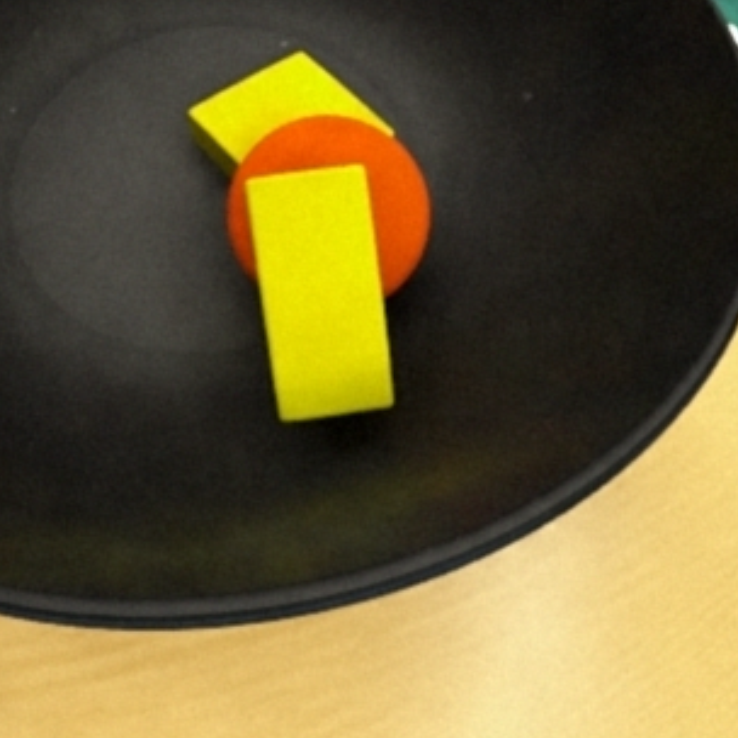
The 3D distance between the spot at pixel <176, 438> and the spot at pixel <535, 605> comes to 3 inches.
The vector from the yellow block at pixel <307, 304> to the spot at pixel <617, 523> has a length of 3 inches.
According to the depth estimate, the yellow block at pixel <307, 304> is 3 inches from the camera.
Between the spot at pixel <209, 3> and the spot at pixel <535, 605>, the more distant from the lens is the spot at pixel <209, 3>.
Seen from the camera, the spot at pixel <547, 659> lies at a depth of 4 inches.
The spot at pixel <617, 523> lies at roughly 4 inches from the camera.
